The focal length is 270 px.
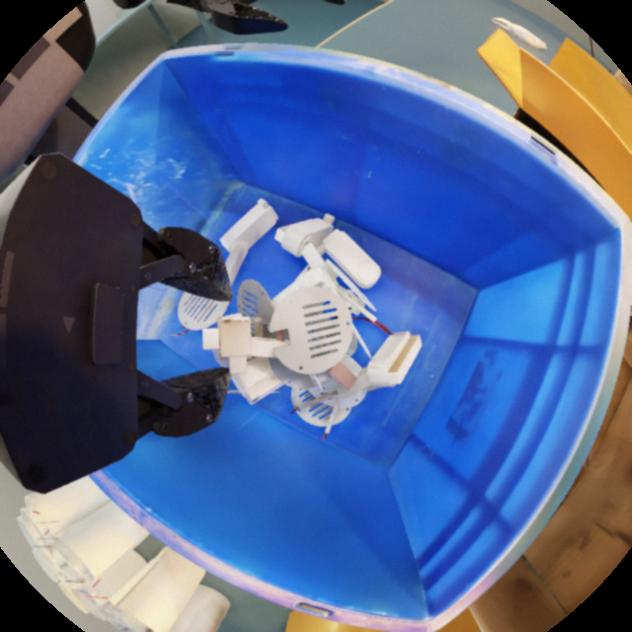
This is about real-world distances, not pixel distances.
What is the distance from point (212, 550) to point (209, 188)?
349 millimetres

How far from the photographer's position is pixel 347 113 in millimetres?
147

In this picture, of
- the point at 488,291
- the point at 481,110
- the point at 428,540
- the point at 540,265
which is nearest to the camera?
the point at 481,110

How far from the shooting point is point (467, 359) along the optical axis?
0.807 feet

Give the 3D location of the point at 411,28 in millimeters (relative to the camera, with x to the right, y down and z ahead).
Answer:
(229, -692, 350)

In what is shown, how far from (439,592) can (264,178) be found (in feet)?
1.400

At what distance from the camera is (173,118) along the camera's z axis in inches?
7.18

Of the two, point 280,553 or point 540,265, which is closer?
point 280,553

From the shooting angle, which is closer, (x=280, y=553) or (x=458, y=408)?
(x=280, y=553)

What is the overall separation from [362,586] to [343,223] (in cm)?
34.9

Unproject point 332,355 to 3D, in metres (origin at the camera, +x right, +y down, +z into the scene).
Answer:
(0.014, 0.034, 0.229)

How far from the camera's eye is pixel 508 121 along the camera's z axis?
0.312 ft

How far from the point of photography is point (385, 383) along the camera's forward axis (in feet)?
0.772

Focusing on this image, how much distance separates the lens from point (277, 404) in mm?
308

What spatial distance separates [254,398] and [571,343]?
0.242 metres

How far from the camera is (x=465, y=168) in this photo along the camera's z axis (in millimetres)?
141

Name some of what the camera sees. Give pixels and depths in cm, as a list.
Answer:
- slotted disc bracket [288, 353]: 21.5 cm

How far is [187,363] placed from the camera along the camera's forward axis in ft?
1.037
